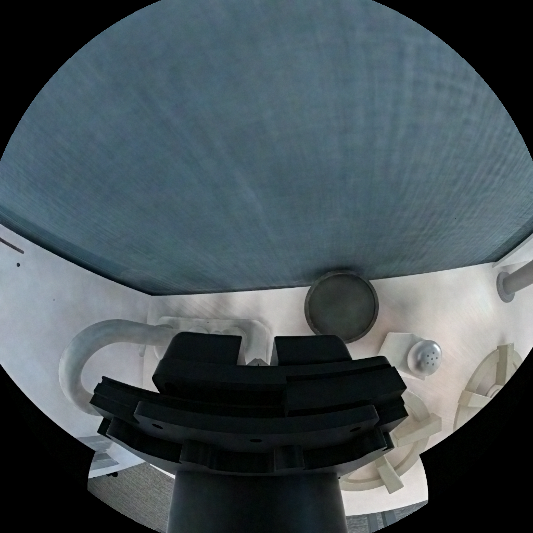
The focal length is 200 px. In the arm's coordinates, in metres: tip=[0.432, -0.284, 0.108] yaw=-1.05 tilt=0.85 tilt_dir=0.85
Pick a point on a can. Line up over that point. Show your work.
Can: pixel (333, 294)
Going straight down, the gripper lands at: (270, 359)
Gap right in the picture ≈ 0.065 m
Gap up in the picture ≈ 0.055 m
Picture right, in the arm's axes = (cos(yaw), sin(yaw)) = (cos(-1.05), sin(-1.05)) = (0.498, -0.867)
Picture up, in the arm's axes = (-sin(yaw), cos(yaw)) = (0.867, 0.498)
Move = gap right * picture right + gap up * picture up = 0.065 * (0.498, -0.867) + 0.055 * (0.867, 0.498) = (0.080, -0.029) m
Goal = tip + move = (0.432, -0.284) + (0.080, -0.029) = (0.512, -0.313) m
Length of the move = sqrt(0.080^2 + (-0.029)^2) = 0.085 m
Lined up before the move (within 0.02 m)? 0.085 >= 0.02, so no
